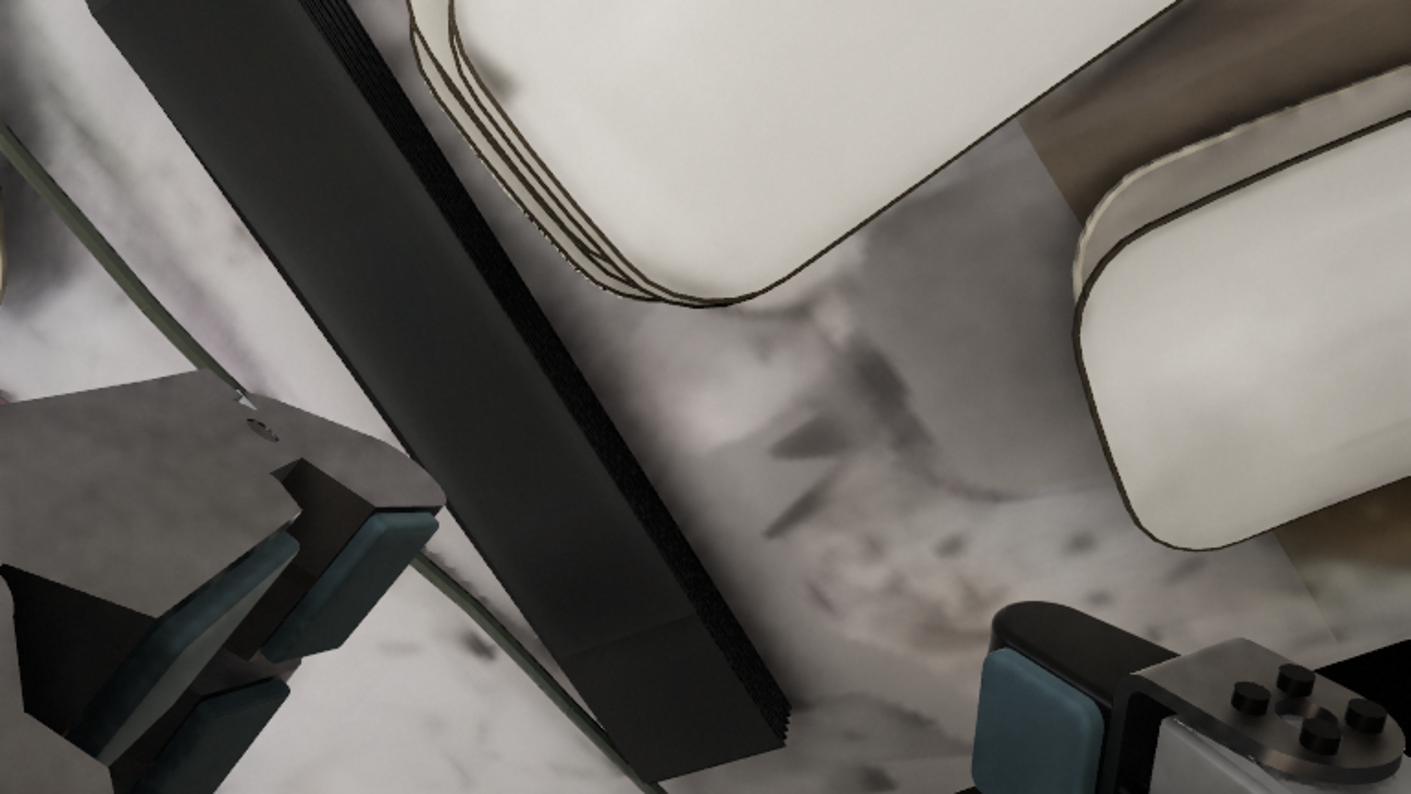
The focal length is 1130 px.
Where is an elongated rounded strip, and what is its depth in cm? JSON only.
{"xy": [1242, 153], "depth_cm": 19.8}
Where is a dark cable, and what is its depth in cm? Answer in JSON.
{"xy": [118, 271], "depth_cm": 25.6}
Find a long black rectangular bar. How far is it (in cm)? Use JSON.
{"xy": [572, 533], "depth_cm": 26.0}
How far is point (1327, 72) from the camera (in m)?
0.20
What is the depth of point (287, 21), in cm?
21.4
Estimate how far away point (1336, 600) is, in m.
0.25
